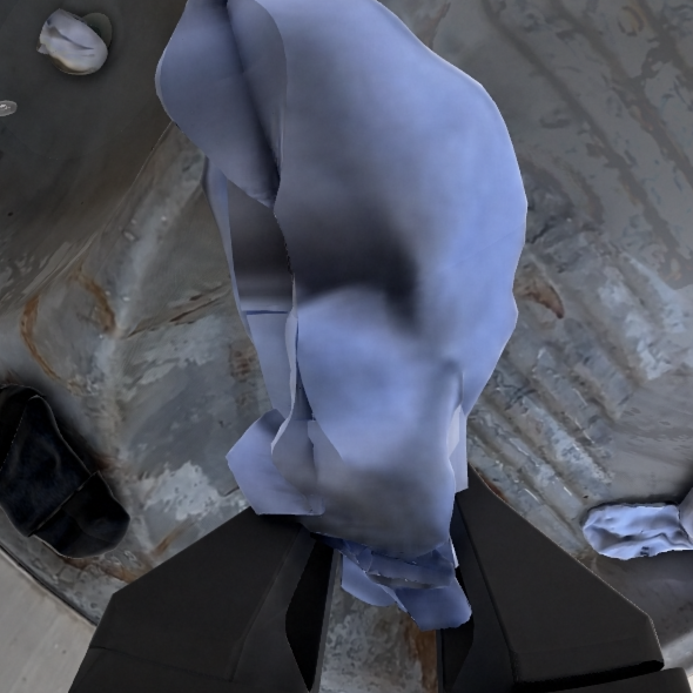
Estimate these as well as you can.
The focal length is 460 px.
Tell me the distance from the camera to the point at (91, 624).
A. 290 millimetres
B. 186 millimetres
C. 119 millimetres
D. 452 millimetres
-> A
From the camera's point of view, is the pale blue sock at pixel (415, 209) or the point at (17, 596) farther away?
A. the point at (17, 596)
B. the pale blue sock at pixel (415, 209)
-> A
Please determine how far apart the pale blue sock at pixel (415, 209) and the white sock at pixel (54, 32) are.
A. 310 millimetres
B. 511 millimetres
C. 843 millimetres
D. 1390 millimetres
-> B
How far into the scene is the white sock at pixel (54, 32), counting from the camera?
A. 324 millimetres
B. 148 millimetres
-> A
